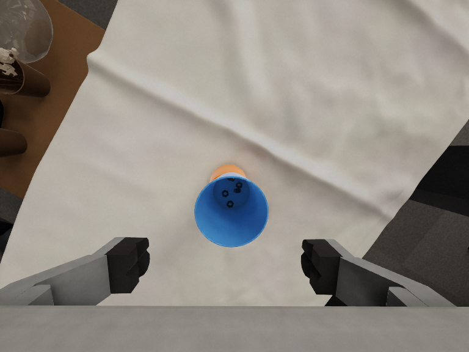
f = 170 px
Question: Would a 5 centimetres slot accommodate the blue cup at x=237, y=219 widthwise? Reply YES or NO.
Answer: NO.

